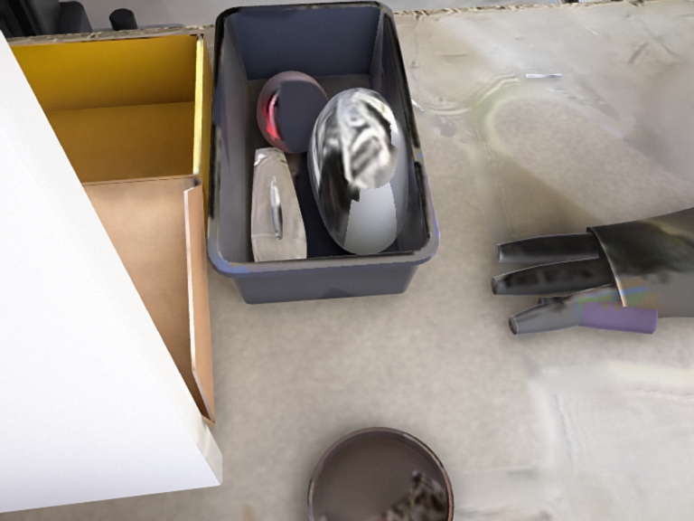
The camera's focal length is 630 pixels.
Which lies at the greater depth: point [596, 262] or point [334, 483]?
Point [596, 262] is the farther one.
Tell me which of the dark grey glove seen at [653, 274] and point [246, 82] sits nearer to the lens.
The dark grey glove seen at [653, 274], by the look of it.
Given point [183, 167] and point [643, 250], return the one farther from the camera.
It's point [183, 167].
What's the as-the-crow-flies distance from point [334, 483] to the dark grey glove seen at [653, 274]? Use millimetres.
Looks like 201 millimetres.
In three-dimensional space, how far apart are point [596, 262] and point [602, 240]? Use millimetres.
Straight line: 14 millimetres.
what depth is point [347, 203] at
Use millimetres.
Its depth is about 327 millimetres.
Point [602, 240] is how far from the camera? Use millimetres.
Around 356 millimetres.
